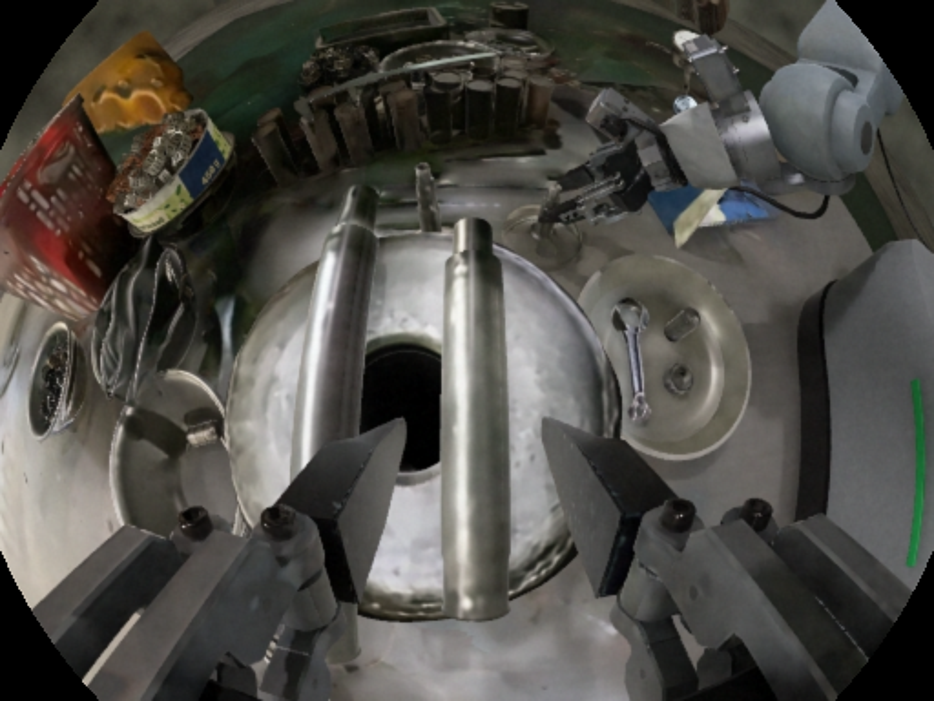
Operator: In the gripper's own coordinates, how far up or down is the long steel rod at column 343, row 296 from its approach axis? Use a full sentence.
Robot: In tool coordinates, the vertical delta from the gripper's pointing axis to the long steel rod at column 343, row 296 is 3.9 cm up.
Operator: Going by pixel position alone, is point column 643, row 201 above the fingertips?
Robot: Yes.
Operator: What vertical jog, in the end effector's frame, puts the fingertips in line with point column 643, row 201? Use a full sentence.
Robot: In the gripper's own frame, the vertical correction needed to align with point column 643, row 201 is 12.3 cm up.
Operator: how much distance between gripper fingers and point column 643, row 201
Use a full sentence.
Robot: The distance from the fingertips to point column 643, row 201 is 26.9 cm.
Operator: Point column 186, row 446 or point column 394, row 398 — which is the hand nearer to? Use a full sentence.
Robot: Of point column 186, row 446 and point column 394, row 398, the fingers are closer to point column 394, row 398.
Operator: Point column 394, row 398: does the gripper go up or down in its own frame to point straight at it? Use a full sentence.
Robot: For pointing at point column 394, row 398, the required vertical shift in the tool frame is down.
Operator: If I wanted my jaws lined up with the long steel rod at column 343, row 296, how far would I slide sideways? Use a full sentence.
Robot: The lateral offset of the long steel rod at column 343, row 296 from the gripper fingertips is 4.7 cm left.
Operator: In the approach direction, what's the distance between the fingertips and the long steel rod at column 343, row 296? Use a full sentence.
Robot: Projected onto the approach axis, the distance from the fingertips to the long steel rod at column 343, row 296 comes to 2.2 cm.
